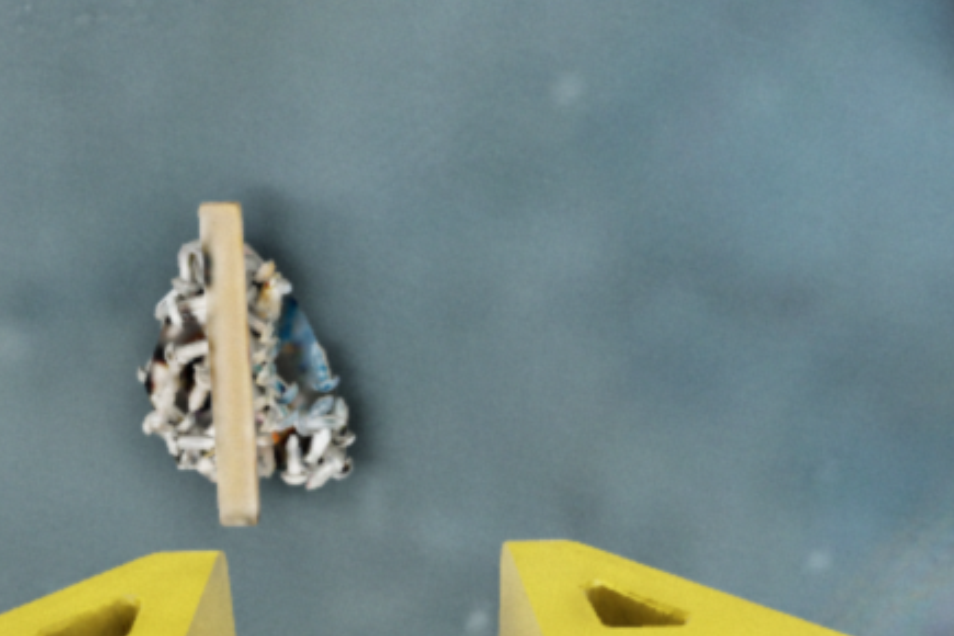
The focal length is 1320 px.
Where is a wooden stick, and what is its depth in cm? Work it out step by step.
Location: (237, 503)
Endpoints: (219, 201), (239, 525)
Size in the image = √((239 - 219)² + (525 - 201)²) = 325 px
Actual size ≈ 4.5 cm
Depth = focal length × actual size / size in the image = 1320 × 4.5 / 325 = 18.3 cm
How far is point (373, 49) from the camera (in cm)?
18.3
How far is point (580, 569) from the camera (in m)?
0.08
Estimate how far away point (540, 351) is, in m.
0.19
